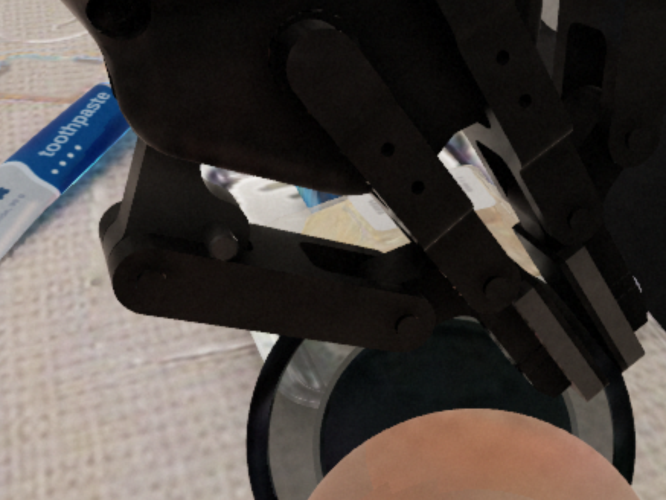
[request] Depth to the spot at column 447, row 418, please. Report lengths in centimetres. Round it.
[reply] 14
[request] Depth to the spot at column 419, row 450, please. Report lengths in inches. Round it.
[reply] 5
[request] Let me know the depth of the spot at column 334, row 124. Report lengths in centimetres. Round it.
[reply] 15
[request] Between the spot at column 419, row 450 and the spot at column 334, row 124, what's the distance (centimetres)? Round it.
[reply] 5
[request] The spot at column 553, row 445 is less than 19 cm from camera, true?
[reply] Yes.
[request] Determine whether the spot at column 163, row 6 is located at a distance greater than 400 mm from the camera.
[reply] No.
